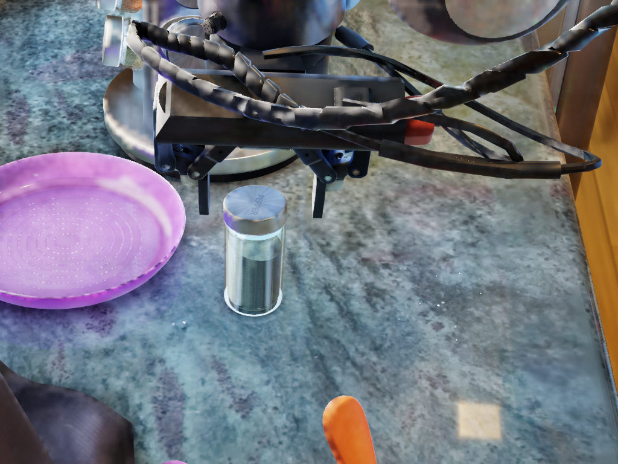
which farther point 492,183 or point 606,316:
point 606,316
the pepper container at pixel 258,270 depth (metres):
0.800
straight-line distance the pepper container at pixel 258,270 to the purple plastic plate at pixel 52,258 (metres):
0.176
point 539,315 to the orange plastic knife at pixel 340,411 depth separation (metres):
0.284
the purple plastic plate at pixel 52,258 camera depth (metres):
0.870
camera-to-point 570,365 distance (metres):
0.808
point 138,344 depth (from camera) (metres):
0.803
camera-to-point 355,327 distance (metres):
0.829
